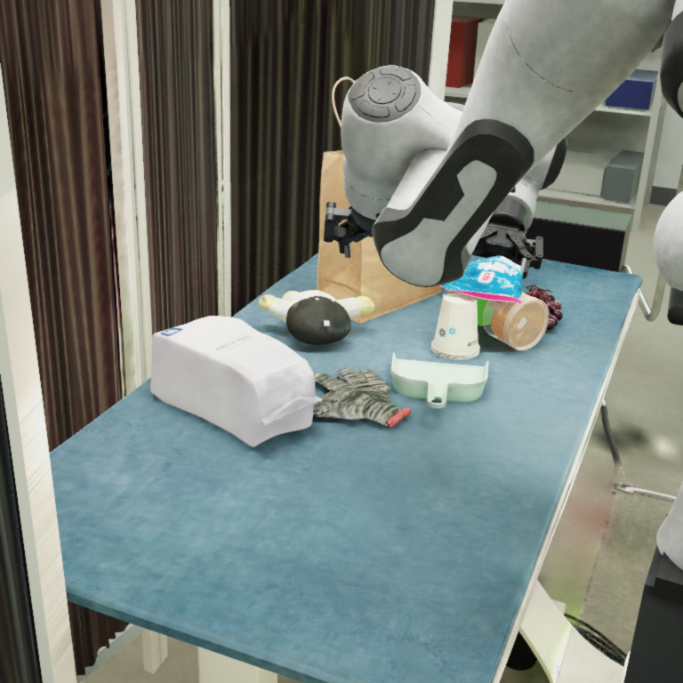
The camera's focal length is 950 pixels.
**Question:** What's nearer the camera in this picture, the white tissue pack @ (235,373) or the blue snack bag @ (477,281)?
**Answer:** The white tissue pack.

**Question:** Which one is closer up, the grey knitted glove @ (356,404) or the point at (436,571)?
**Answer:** The point at (436,571).

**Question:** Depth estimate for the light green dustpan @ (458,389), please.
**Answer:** 1.30 meters.

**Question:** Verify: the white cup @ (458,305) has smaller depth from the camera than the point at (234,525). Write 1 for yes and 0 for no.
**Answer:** 0

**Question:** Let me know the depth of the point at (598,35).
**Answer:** 0.64 meters.

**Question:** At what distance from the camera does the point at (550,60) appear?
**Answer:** 0.68 meters.

